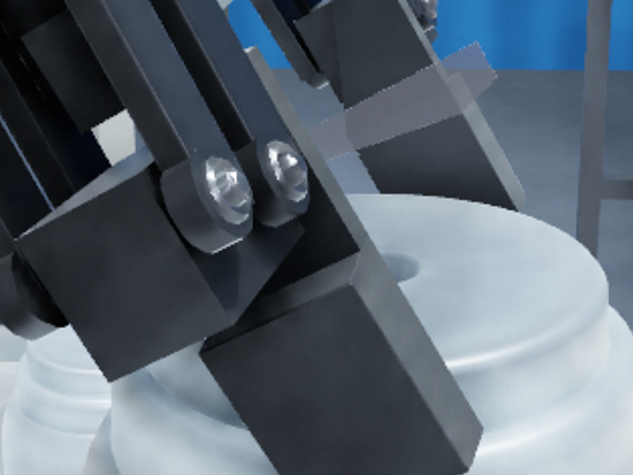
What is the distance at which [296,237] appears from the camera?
0.330 feet

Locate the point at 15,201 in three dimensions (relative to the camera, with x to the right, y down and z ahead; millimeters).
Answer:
(-21, -3, 92)

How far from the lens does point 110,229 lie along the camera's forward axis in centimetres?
8.7

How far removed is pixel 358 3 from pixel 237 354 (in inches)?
2.61

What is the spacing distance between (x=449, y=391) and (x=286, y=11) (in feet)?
0.24

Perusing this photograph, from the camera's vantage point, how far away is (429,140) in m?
0.16

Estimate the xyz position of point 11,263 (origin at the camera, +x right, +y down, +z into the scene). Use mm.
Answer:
(-21, 2, 89)

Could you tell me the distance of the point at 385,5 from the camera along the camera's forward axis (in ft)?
0.51

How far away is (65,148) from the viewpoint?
10.0 cm

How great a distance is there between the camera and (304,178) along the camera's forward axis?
96 millimetres

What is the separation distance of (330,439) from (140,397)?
0.099ft

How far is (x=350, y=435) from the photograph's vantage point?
10.3cm

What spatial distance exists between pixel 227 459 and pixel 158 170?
0.04m

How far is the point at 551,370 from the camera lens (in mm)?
120

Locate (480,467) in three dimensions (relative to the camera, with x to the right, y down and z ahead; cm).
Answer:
(1.5, 2.1, 11.5)

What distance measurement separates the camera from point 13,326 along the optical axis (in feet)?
0.29
